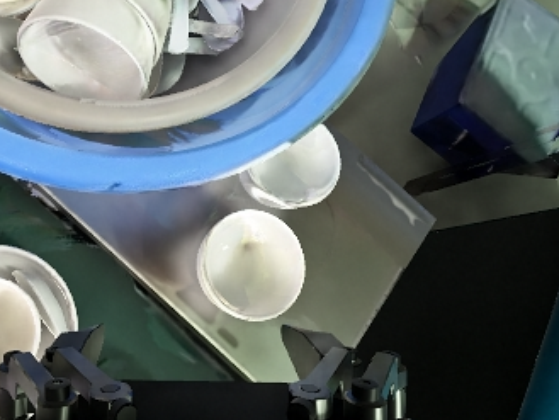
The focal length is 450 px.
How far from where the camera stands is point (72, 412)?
0.105 meters

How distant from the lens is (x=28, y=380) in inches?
4.51

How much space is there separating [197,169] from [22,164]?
0.301 ft

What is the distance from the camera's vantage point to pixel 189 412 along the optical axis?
0.119 metres

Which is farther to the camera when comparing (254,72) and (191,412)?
(254,72)

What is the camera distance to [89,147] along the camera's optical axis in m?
0.297

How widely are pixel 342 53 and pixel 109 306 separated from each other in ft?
0.809

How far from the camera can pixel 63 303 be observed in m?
0.289

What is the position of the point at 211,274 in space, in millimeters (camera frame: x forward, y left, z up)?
(327, 51, -46)

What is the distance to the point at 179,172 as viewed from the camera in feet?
0.778

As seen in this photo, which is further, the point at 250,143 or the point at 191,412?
the point at 250,143

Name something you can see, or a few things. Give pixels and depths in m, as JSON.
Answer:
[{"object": "cup", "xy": [240, 252], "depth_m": 0.341}]

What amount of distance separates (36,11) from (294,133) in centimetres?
15.7

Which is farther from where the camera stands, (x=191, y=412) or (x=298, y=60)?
(x=298, y=60)

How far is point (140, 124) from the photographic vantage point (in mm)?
235

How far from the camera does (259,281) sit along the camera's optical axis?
340 millimetres

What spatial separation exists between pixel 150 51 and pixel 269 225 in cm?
14.1

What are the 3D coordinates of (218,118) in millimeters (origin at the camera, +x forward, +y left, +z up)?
(343, 48, 71)
